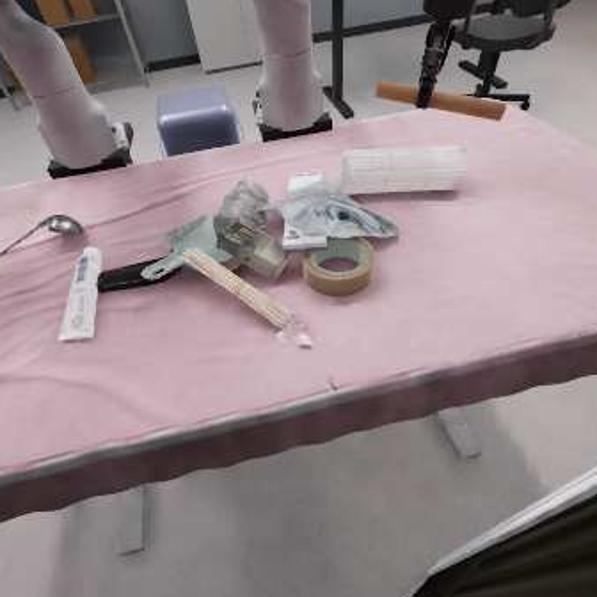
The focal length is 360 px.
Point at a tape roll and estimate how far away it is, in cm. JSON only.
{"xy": [324, 281], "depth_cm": 51.6}
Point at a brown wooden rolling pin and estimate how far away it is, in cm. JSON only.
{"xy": [446, 105], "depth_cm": 62.3}
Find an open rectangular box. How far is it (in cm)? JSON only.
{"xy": [269, 254], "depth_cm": 54.4}
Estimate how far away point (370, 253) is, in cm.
53.6
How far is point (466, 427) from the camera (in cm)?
111.5
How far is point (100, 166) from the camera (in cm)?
84.3
